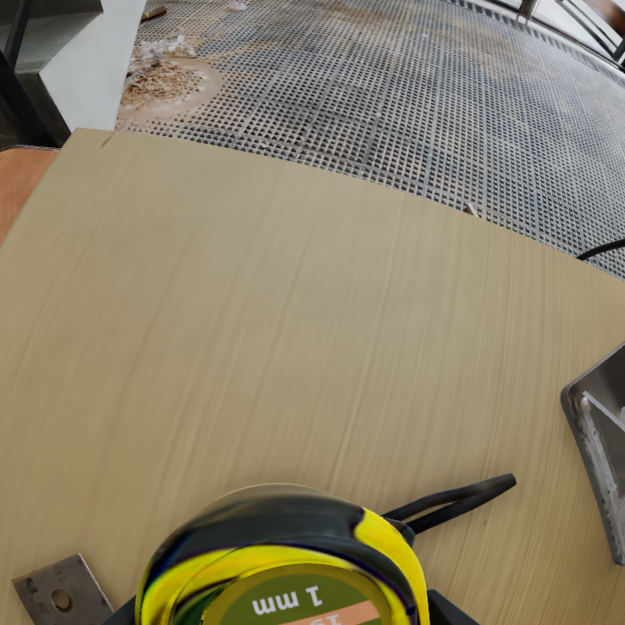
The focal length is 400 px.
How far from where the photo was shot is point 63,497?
11.6 cm

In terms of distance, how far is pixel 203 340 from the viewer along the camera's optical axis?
142 millimetres

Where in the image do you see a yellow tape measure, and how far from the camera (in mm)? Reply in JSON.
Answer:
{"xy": [316, 607], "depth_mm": 63}

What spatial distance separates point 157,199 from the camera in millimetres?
163

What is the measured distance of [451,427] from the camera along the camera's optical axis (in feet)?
0.454

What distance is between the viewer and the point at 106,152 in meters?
0.172

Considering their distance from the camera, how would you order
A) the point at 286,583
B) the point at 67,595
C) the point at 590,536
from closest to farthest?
the point at 286,583
the point at 67,595
the point at 590,536

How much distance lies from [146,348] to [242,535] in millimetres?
91

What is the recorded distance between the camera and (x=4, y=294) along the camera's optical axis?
0.464 ft

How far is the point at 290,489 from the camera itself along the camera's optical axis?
9.0 cm

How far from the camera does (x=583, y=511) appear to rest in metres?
0.129

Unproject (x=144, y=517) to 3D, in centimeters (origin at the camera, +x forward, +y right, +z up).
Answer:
(11.8, -5.7, -7.1)

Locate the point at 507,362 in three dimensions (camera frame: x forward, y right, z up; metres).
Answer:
(0.149, 0.079, -0.019)

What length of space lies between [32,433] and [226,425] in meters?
0.078

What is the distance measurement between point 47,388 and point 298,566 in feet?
0.394

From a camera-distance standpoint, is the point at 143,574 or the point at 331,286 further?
the point at 331,286

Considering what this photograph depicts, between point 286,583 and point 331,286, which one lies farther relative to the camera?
point 331,286

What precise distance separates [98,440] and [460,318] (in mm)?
146
